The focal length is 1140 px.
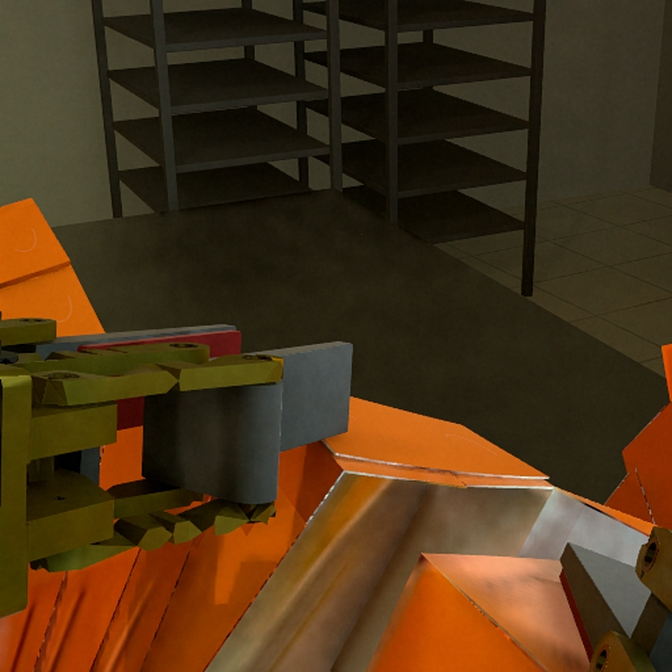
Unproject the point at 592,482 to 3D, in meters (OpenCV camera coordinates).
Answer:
(0.207, 0.118, 0.920)

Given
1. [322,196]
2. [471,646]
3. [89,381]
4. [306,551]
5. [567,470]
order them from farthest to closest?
1. [322,196]
2. [567,470]
3. [306,551]
4. [471,646]
5. [89,381]

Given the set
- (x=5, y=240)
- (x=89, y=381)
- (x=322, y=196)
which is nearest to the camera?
(x=89, y=381)

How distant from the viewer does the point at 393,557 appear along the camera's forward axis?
379 mm

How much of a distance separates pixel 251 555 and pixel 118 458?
8.2 cm

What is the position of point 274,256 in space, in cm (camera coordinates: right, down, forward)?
(-7.8, -10.2, 146.5)

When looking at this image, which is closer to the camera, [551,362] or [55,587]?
[55,587]

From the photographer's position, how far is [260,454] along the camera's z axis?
0.732 ft

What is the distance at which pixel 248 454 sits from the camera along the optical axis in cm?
22.3

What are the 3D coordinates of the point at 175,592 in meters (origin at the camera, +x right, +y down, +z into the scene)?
(-0.044, 0.071, 0.314)

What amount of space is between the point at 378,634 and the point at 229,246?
3.832ft

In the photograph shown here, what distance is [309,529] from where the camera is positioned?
0.353 m

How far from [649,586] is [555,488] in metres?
0.157

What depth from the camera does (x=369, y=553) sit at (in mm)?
373

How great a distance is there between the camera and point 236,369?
0.709ft

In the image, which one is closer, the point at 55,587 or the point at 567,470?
the point at 55,587

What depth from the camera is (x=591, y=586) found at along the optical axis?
8.69 inches

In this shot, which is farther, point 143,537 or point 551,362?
point 551,362

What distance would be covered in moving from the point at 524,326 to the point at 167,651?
3.153ft

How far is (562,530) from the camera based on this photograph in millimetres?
342

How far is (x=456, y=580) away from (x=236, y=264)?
1.231m

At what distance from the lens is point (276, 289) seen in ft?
4.436

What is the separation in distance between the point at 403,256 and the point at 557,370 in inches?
15.05
